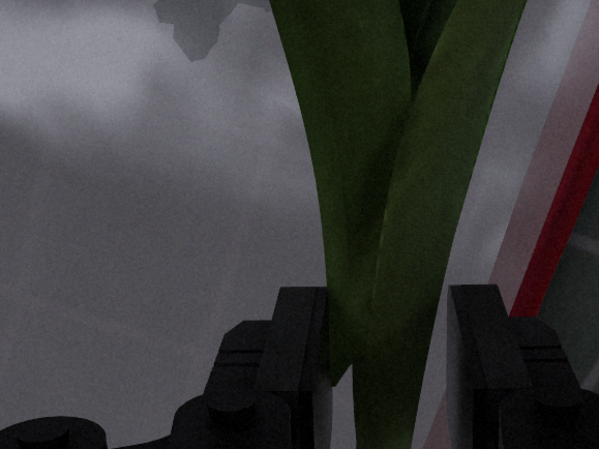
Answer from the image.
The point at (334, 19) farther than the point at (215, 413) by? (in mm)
Something like 26 mm.
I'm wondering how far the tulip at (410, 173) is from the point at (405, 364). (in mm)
About 28 mm.
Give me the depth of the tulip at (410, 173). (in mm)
That's 139 mm.
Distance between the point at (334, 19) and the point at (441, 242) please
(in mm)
~32 mm
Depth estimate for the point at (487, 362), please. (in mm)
Close to 129 mm.
